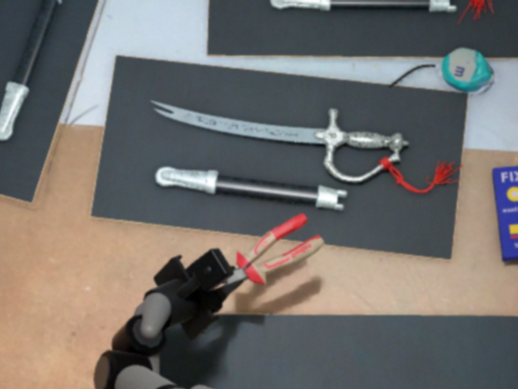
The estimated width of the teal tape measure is 0.07 m.
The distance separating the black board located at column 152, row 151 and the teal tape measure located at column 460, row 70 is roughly 0.46 m.
